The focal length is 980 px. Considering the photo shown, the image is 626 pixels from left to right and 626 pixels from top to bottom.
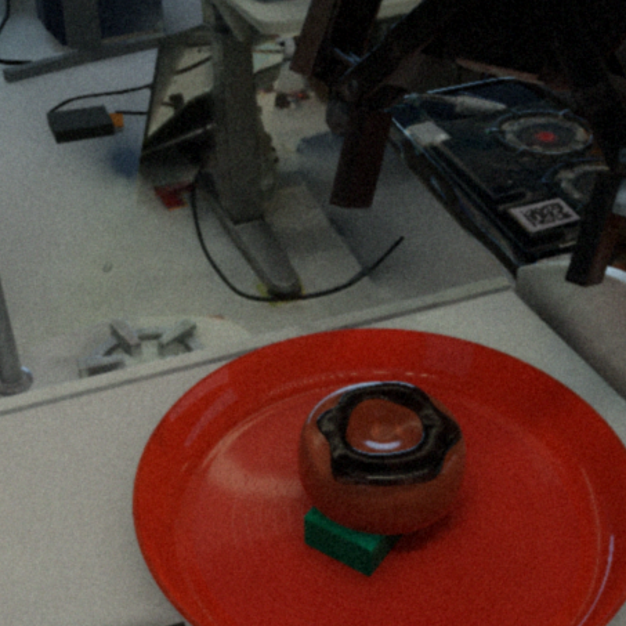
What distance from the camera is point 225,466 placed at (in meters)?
0.391

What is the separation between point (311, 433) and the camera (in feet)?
1.133

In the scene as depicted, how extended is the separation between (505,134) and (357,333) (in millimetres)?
683

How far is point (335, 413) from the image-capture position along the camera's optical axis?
13.79 inches

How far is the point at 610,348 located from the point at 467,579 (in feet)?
0.481

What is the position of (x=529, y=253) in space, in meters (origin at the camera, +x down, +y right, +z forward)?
(-0.052, 0.189, 0.861)

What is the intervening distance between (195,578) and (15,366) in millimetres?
719

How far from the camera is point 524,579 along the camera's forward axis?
0.345 m

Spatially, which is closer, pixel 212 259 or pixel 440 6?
pixel 440 6

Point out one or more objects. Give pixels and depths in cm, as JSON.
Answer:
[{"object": "green block", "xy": [339, 539], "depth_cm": 34.1}]

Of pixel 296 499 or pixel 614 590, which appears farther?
pixel 296 499

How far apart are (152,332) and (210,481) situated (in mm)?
720

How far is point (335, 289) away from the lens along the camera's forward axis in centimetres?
195.4

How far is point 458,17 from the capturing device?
0.331 m

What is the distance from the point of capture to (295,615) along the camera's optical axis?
33.2 cm

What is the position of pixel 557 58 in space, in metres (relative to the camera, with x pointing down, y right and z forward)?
(-0.080, 0.077, 0.312)

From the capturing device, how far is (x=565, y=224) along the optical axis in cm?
88.0
